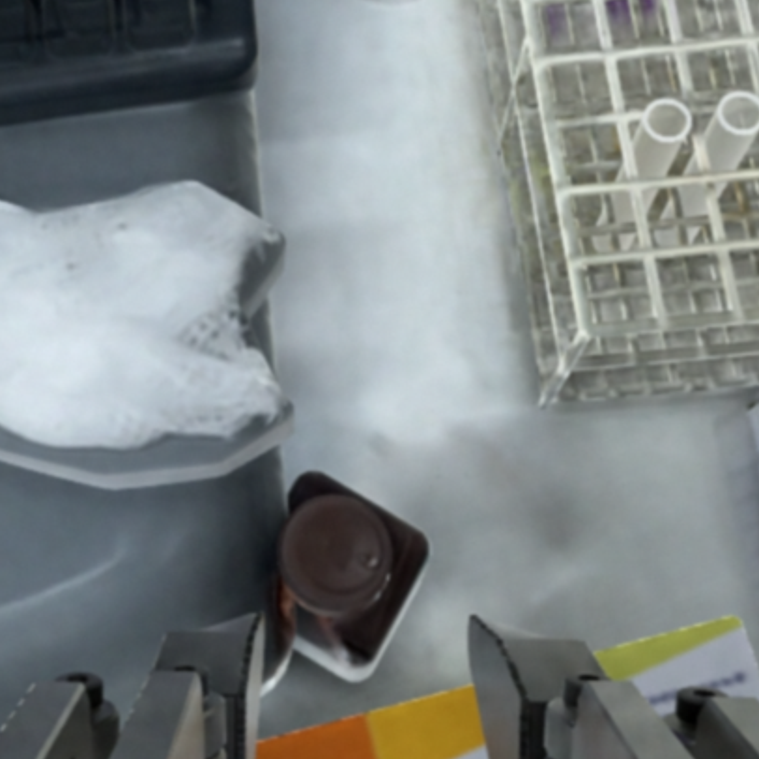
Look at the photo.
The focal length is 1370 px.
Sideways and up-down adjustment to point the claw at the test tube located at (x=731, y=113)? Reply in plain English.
Go 10 centimetres right and 10 centimetres up.

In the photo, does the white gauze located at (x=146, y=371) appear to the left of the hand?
yes

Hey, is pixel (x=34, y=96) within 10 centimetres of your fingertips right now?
no

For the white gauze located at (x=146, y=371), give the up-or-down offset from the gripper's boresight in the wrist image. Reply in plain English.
I'd say 4 centimetres up.

